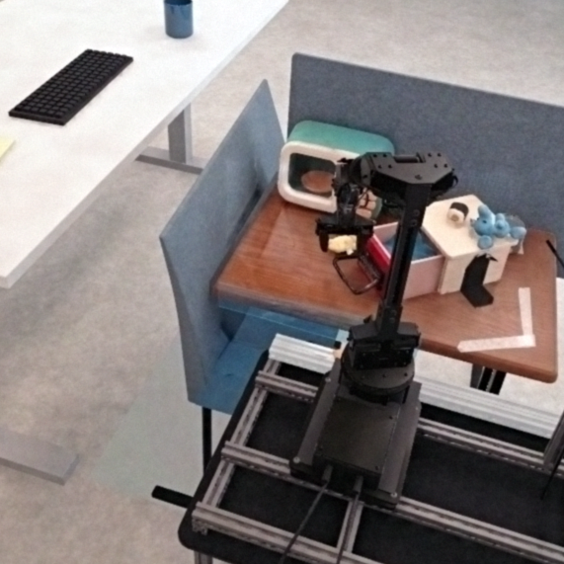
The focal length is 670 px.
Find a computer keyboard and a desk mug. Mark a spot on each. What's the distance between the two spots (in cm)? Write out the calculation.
Computer keyboard: pixel (60, 93), depth ≈ 154.2 cm
Desk mug: pixel (180, 21), depth ≈ 184.4 cm
Offset in the image plane ≈ 32.8 cm
Depth offset = 184.4 − 154.2 = 30.2 cm
Total distance = √(offset in the image plane² + depth offset²) = √(32.8² + 30.2²) = 44.6 cm
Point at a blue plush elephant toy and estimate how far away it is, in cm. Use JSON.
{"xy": [485, 217], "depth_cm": 117.4}
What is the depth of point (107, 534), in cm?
146.9
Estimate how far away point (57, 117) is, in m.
1.454
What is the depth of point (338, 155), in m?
1.290
